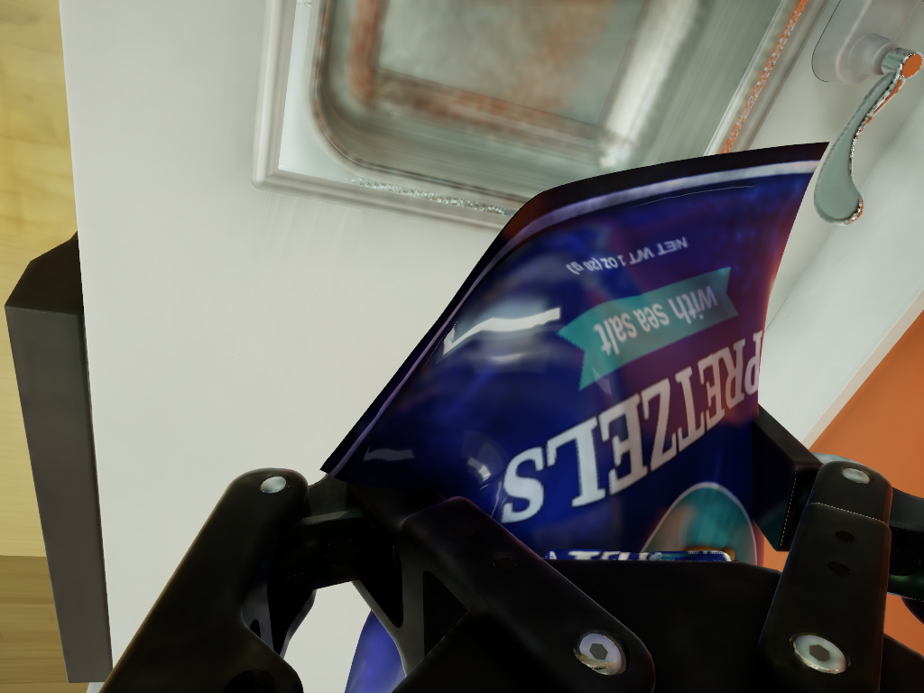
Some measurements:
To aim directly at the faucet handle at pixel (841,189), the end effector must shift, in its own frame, up.
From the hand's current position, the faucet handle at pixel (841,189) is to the right.
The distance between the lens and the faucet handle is 40 centimetres.
